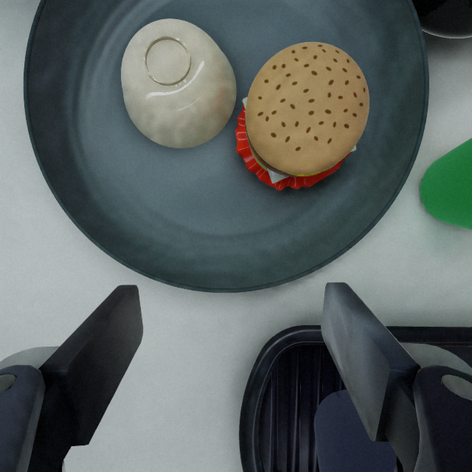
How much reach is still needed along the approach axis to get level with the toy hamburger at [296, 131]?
0.053 meters
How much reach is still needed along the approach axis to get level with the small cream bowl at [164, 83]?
0.087 meters
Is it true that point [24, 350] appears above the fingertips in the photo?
no
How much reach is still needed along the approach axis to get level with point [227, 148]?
0.115 meters
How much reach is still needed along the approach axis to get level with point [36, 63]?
0.100 meters
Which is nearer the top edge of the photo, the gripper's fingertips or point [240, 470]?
the gripper's fingertips
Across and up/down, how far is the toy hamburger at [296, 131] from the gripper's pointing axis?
0.031 meters right and 0.064 meters up
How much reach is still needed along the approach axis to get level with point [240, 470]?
0.063 meters
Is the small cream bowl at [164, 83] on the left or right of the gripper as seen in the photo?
left
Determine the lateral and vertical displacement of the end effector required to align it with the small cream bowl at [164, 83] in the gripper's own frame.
0.041 meters left and 0.094 meters up
